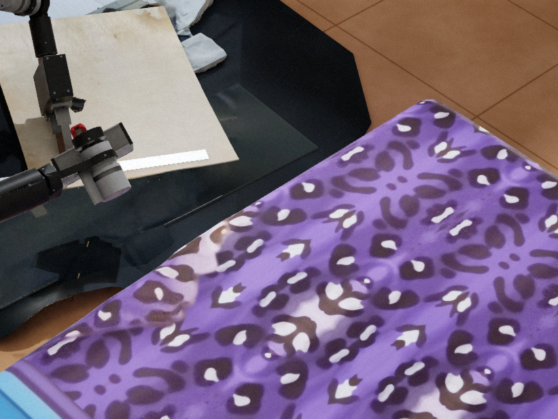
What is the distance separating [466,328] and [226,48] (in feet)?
3.33

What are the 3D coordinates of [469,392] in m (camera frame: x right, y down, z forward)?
(0.305, 0.293, 2.233)

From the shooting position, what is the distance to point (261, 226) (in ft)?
8.09

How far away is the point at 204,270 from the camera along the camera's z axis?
93.27 inches

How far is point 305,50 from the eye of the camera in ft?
10.16

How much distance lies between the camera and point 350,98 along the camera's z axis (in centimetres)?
298.8

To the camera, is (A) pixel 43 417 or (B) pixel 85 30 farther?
(B) pixel 85 30

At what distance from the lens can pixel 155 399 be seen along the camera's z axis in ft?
7.06

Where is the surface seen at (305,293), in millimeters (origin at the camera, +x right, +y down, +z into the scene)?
(44, 142, 2353)

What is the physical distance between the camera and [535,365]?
229.2 centimetres

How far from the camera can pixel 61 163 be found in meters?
2.46

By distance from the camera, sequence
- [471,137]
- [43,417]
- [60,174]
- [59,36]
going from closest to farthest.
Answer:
[43,417] → [60,174] → [471,137] → [59,36]

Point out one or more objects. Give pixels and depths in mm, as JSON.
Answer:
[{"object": "silver metal ruler", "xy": [167, 157], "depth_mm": 2765}]

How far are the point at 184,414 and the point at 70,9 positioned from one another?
123.4cm

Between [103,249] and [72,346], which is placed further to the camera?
[103,249]

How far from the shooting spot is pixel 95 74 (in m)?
2.91

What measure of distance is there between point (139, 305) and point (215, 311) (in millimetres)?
126

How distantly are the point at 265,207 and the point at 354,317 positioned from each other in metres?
0.29
